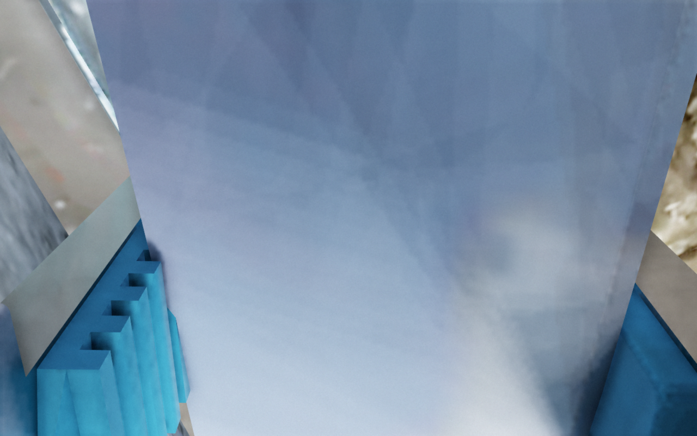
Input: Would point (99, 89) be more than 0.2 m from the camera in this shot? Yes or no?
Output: Yes
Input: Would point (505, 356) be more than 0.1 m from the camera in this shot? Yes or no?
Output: No
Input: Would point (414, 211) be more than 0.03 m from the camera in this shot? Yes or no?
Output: Yes
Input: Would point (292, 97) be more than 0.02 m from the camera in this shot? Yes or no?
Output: Yes
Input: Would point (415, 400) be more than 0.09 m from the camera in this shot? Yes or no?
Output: No
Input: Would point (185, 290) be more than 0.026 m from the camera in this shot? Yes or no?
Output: Yes
